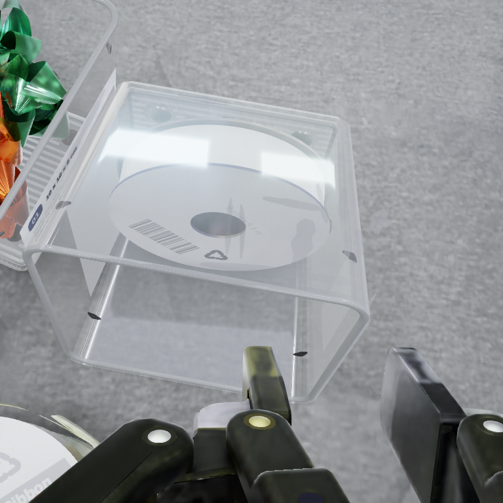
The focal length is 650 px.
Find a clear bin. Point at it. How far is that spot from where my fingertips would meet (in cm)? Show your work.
Where the fingertips would meet: at (328, 382), depth ≈ 16.7 cm
Clear bin: at (158, 281), depth ≈ 27.9 cm
Ahead = object depth - fingertip depth = 27.9 - 16.7 = 11.2 cm
Right of the fingertips ≈ -5.4 cm
Down from the fingertips ≈ -2.0 cm
Total distance = sqrt(ahead^2 + right^2 + down^2) = sqrt(11.2^2 + (-5.4)^2 + (-2.0)^2) = 12.6 cm
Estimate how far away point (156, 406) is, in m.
0.26
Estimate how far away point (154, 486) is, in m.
0.10
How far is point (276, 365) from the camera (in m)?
0.15
